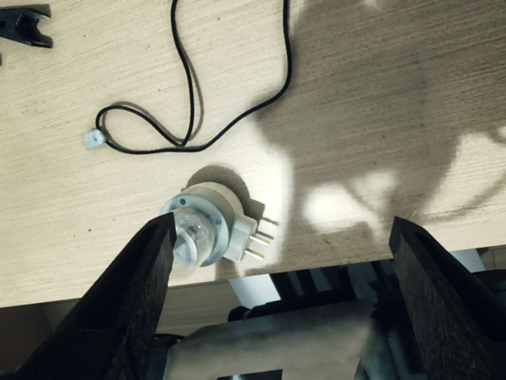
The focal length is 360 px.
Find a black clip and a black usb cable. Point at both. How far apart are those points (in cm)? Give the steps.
Black clip: at (13, 28), depth ≈ 28.6 cm
Black usb cable: at (96, 138), depth ≈ 30.6 cm
Gap in the image plane ≈ 10.1 cm
Depth gap = 30.6 - 28.6 = 2.0 cm
Straight-line distance = √(gap in the image plane² + depth gap²) = √(10.1² + 2.0²) = 10.3 cm
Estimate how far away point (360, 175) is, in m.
0.270
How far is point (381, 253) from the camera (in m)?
0.280
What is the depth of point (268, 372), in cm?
27.0
